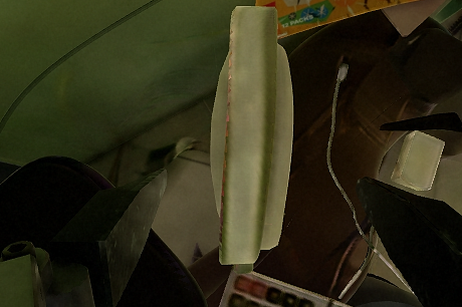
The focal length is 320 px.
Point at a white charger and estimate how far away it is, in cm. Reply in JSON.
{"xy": [417, 161], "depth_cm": 35.1}
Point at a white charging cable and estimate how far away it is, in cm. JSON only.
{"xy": [343, 67], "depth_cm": 39.0}
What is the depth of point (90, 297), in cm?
6.8
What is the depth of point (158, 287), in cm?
27.9
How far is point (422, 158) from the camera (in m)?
0.35
